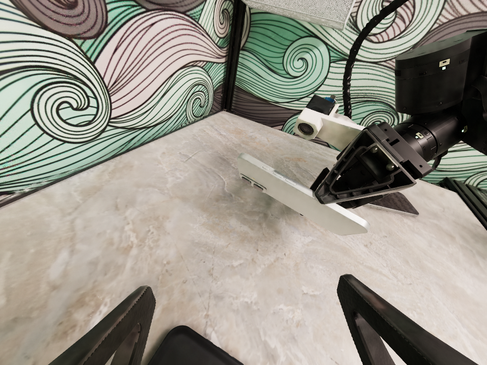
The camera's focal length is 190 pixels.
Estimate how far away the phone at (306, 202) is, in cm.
19.5
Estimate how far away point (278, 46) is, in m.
0.566
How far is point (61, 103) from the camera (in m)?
0.289
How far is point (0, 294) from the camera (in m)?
0.172
